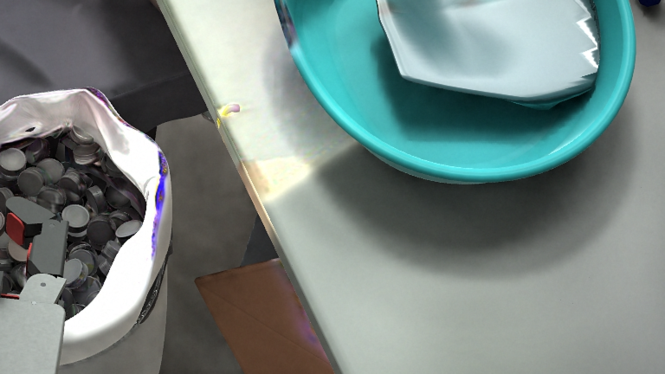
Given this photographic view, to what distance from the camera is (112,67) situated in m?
1.995

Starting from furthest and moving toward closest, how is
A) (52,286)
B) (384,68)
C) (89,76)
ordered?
(89,76)
(384,68)
(52,286)

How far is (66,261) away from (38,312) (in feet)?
0.926

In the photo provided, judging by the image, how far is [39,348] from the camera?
163.7 cm

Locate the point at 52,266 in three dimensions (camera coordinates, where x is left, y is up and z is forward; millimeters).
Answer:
(297, -84, 1736)

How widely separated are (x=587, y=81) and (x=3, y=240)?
69.2 cm

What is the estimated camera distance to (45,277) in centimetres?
172.1

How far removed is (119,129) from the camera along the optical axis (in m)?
1.908

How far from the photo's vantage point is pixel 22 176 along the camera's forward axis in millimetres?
1931

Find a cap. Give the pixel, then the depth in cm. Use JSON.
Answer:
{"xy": [8, 164], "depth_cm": 192.8}

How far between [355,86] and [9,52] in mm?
454

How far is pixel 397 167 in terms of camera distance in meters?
1.740

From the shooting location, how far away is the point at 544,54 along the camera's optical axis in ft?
5.957

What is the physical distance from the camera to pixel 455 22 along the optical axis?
5.971 ft

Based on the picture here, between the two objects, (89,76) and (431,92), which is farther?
(89,76)

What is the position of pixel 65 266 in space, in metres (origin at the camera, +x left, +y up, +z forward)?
(0.307, -0.091, 1.877)

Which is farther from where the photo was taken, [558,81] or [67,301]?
[67,301]

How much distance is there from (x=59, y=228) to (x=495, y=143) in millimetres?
487
